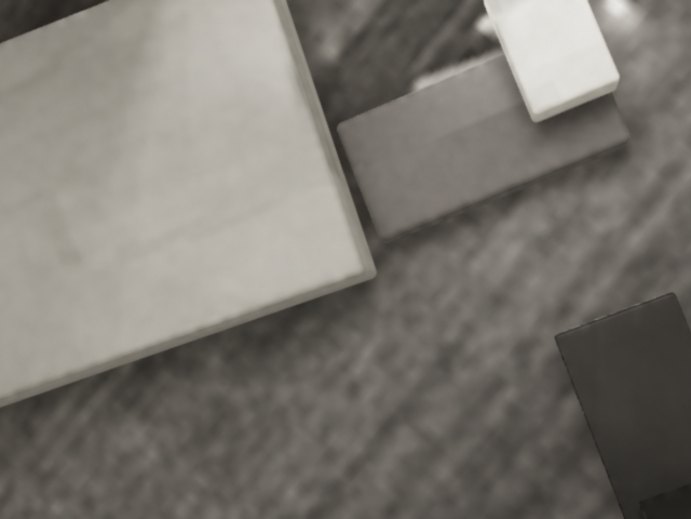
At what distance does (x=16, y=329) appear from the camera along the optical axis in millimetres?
636

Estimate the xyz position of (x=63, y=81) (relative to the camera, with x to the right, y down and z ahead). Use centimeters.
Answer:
(-16.4, -10.3, 64.0)

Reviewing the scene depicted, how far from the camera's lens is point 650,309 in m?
0.601

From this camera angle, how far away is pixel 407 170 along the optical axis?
63.3cm

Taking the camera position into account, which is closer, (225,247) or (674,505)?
(674,505)

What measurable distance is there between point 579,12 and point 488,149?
0.297ft

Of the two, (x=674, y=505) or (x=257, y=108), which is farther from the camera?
(x=257, y=108)

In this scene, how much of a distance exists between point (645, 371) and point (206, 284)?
9.77 inches

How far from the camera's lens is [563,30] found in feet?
1.943

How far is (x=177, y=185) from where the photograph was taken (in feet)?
2.048

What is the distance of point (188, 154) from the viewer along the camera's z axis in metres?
0.624

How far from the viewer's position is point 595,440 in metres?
0.602

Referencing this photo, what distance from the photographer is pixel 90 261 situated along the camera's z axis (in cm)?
63.1

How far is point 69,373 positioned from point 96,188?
4.21 inches

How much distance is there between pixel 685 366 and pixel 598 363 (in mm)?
46

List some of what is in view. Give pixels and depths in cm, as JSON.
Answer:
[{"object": "grey slab", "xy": [531, 140], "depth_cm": 62.2}]

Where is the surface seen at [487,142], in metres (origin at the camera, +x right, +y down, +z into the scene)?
(0.081, -0.067, 0.626)

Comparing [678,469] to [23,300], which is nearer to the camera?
[678,469]
